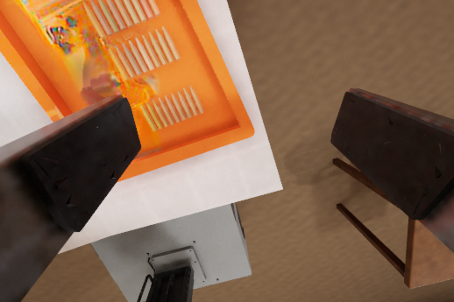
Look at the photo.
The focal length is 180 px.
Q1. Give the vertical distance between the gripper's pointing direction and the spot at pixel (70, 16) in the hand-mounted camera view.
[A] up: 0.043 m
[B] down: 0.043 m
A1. [A] up: 0.043 m

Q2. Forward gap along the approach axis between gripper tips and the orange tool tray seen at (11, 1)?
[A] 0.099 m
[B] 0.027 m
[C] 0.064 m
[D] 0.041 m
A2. [C] 0.064 m

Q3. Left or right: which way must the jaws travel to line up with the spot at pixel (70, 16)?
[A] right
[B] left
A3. [B] left

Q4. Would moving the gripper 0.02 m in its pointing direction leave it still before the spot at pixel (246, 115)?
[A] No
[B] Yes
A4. [B] Yes

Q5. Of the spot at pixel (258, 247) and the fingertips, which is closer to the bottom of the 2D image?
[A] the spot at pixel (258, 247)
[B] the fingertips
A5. [A] the spot at pixel (258, 247)

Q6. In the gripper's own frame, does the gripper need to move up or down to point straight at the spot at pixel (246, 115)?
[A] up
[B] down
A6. [B] down

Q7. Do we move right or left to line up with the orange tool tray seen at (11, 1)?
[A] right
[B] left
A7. [B] left

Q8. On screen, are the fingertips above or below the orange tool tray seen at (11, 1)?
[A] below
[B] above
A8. [A] below

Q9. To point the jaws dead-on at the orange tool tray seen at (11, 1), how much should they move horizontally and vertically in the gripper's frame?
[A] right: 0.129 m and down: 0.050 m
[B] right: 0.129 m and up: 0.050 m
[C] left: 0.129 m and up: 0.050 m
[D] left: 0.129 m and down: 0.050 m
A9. [C] left: 0.129 m and up: 0.050 m

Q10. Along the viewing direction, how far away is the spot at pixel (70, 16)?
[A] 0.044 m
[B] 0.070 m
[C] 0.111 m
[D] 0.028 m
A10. [C] 0.111 m

